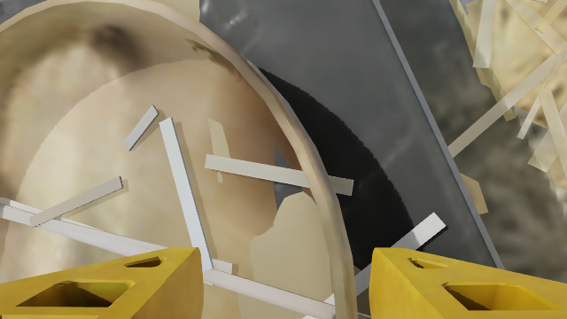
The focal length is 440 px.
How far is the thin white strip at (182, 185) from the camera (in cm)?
13.3
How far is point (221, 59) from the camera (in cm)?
12.1
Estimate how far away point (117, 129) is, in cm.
14.6
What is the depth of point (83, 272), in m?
0.067
